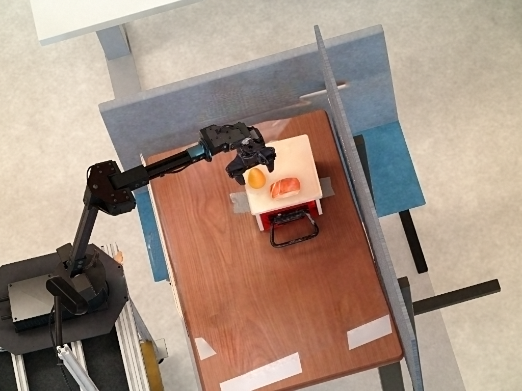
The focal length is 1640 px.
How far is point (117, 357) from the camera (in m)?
3.257
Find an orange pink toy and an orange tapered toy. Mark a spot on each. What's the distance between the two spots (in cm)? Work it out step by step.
Orange pink toy: at (289, 185), depth ≈ 320.2 cm
Orange tapered toy: at (256, 176), depth ≈ 320.6 cm
Gap in the image plane ≈ 6.7 cm
Depth gap = 320.6 - 320.2 = 0.4 cm
Distance = √(gap in the image plane² + depth gap²) = √(6.7² + 0.4²) = 6.7 cm
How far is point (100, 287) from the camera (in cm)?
318.1
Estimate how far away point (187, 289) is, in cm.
327.3
